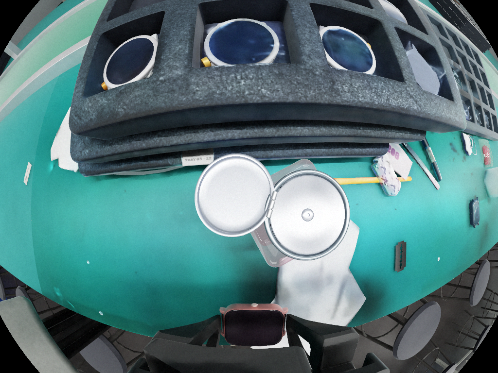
camera view, up or down, to get the fingers pointed at the white patterned block at [380, 163] up
For the fingers to point straight at the dark pen at [435, 169], how much horizontal and vertical travel is needed? (Unit: millimeters) right: 285 millimeters, up: 145 millimeters
Where's the white patterned block at [380, 163] relative to the claw, left or right? right
How far from the camera would you say the dark pen at [435, 169] is? (Unit: millimeters) about 200 millimeters
Approach-axis distance from fingertips to the white patterned block at [380, 163], please. (Unit: millimeters) about 48 millimeters
